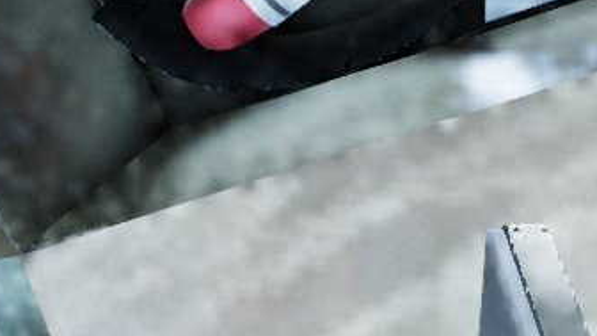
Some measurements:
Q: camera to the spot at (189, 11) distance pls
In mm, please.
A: 485
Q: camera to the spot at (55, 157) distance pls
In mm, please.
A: 446
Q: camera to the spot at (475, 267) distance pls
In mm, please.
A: 375
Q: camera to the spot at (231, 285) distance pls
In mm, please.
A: 390
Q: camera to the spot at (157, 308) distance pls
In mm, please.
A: 396
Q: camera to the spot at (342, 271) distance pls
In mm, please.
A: 383
